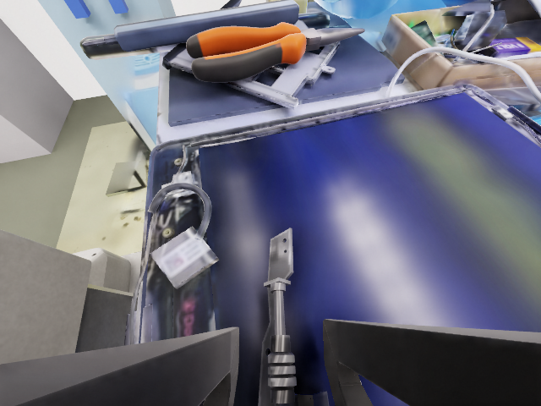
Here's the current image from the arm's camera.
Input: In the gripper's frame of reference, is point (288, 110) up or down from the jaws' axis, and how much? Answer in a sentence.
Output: The up/down offset of point (288, 110) from the tool axis, in the gripper's own frame, is 14 cm up.
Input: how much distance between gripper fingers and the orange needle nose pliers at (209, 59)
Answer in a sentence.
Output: Distance from the claw tips to the orange needle nose pliers is estimated at 19 cm.
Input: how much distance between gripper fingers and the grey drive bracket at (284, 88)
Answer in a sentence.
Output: Distance from the claw tips to the grey drive bracket at (284, 88) is estimated at 18 cm.
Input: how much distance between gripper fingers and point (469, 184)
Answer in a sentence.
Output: Distance from the claw tips to point (469, 184) is estimated at 13 cm.
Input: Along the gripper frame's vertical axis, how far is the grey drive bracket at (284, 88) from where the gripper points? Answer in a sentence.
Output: In the gripper frame, the vertical correction needed to align with the grey drive bracket at (284, 88) is 16 cm up.
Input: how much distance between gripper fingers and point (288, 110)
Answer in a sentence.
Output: Distance from the claw tips to point (288, 110) is estimated at 17 cm.
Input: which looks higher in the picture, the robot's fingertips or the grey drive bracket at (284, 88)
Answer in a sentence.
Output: The grey drive bracket at (284, 88) is higher in the picture.
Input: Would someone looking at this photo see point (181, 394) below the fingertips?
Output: Yes.
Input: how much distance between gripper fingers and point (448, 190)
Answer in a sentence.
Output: Distance from the claw tips to point (448, 190) is estimated at 12 cm.
